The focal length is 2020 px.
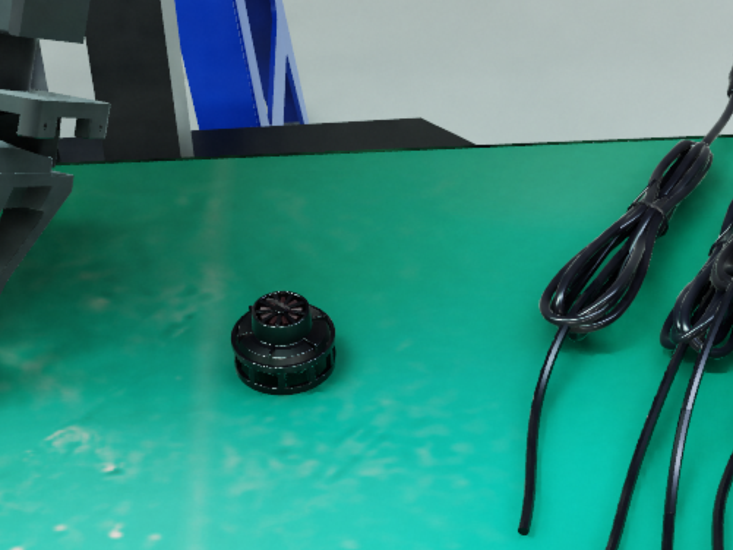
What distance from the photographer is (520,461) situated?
71.6cm

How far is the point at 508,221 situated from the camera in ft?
2.71

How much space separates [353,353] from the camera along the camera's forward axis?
0.77m

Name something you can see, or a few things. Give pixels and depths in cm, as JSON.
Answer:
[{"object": "cable", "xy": [645, 234], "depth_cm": 78.8}, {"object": "black round housing", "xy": [269, 326], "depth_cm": 73.9}]

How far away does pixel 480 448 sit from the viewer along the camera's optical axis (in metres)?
0.72

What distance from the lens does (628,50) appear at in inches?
89.28

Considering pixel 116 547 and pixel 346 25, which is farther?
pixel 346 25

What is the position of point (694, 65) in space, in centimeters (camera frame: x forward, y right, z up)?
(223.8, 36.2, 23.2)

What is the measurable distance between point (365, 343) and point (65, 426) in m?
0.12

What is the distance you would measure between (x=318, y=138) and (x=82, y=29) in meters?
0.97

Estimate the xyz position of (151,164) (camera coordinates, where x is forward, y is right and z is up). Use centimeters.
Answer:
(86.9, -9.2, 4.7)

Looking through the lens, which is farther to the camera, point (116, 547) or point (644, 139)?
point (644, 139)

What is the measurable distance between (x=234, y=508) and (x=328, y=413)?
0.187ft

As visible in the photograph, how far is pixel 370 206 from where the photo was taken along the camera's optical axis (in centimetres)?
83.8

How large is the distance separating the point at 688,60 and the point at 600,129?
0.17m

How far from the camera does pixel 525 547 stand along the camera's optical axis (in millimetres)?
683

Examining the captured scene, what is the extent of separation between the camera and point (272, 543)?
69.0 centimetres

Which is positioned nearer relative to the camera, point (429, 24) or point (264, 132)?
point (264, 132)
